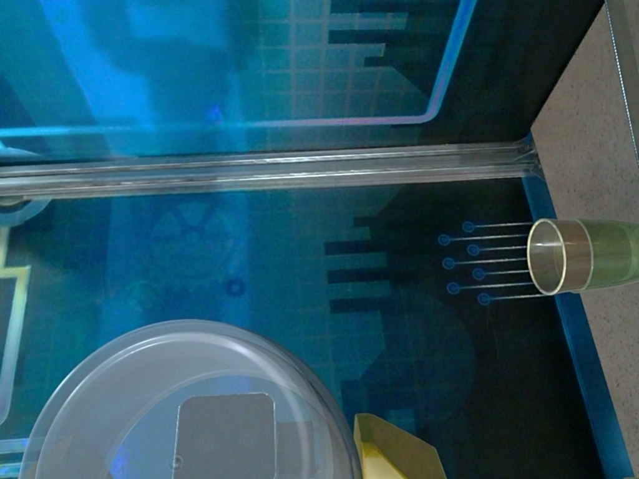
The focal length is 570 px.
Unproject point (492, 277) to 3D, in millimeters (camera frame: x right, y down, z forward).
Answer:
(237, 52, 783)

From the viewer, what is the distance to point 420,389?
71.0 centimetres

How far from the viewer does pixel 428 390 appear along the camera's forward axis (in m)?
0.709

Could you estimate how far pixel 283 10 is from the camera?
60.4 centimetres

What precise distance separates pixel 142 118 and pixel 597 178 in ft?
1.838

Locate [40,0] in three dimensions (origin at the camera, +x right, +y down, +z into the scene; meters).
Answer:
(-0.282, -0.241, 0.575)

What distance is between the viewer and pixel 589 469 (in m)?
0.674

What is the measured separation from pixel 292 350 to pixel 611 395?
37.3 centimetres

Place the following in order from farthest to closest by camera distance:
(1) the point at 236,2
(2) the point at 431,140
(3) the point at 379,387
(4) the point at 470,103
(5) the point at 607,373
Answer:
(2) the point at 431,140
(4) the point at 470,103
(3) the point at 379,387
(5) the point at 607,373
(1) the point at 236,2

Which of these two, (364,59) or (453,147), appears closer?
(364,59)

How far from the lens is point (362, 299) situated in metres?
0.761

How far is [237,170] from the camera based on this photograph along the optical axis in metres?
0.802

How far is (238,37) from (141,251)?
323 millimetres

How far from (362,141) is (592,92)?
0.993ft

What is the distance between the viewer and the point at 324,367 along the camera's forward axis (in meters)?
0.718

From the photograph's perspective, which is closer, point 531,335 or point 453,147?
point 531,335

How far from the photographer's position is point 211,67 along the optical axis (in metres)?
0.671
